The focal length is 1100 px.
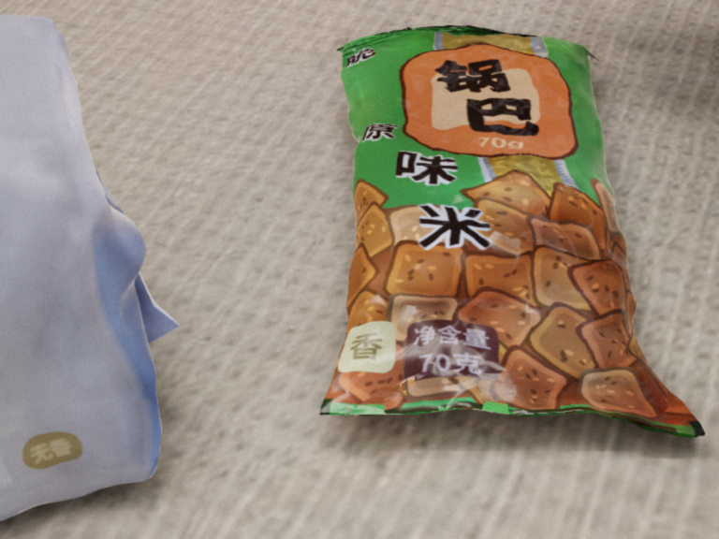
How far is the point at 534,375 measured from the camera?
308 millimetres

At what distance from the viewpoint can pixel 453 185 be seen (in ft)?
1.15

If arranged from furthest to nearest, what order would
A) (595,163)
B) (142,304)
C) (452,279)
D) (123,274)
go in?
(595,163)
(452,279)
(142,304)
(123,274)

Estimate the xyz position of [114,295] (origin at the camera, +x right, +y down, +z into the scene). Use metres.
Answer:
(-0.061, 0.006, 0.273)

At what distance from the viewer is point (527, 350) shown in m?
0.31

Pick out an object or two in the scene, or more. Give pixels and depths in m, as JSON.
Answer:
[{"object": "green snack bag", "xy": [447, 164], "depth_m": 0.360}]

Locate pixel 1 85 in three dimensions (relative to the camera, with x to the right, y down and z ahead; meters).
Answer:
(-0.088, -0.045, 0.272)

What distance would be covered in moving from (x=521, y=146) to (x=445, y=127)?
0.092 feet

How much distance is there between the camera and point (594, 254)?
0.34 metres

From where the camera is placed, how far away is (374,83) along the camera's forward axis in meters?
0.40

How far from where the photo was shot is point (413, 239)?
0.33 m

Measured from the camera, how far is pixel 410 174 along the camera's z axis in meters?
0.35

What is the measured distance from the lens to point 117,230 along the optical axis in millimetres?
273

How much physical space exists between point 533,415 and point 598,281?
0.06 meters

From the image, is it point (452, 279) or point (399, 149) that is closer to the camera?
point (452, 279)

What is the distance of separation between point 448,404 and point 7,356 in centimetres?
11.7

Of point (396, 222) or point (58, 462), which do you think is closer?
point (58, 462)

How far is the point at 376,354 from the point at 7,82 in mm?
121
